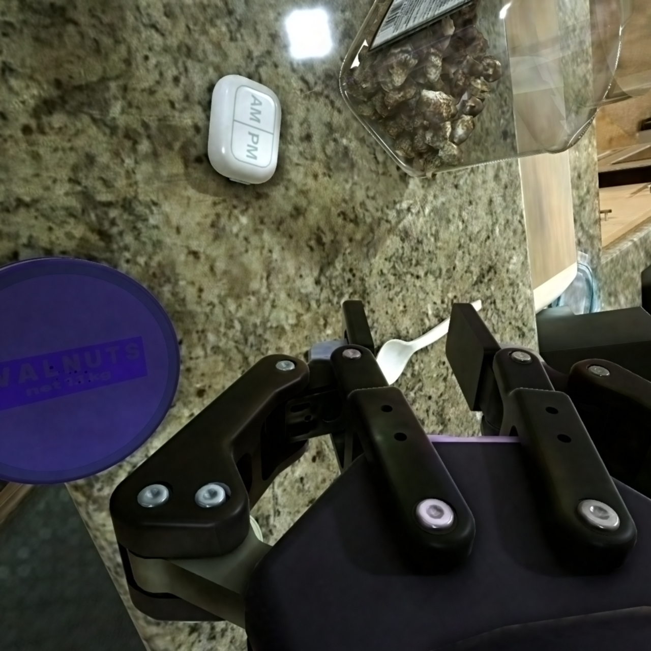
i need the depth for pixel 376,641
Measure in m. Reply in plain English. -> 0.062 m or so.
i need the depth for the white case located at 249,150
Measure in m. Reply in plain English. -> 0.281 m or so.
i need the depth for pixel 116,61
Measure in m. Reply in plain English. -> 0.251 m or so.
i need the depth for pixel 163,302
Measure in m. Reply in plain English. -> 0.280 m or so.
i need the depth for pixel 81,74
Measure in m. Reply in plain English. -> 0.242 m or so.
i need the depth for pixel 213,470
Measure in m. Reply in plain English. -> 0.086 m or so.
